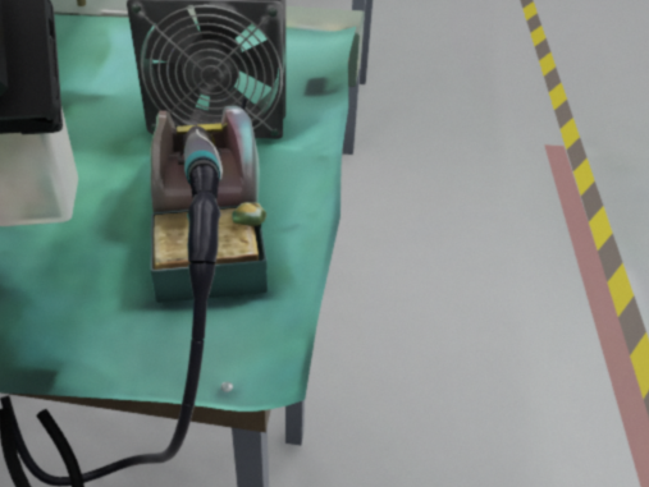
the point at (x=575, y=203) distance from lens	71 in
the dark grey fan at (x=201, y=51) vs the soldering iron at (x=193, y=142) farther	the dark grey fan
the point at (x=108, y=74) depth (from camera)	28 in
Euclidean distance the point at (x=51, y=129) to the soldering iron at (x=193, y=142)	4 in
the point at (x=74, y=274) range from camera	19 in
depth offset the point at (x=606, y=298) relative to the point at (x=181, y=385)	45 in
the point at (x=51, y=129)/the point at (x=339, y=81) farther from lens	the point at (x=339, y=81)
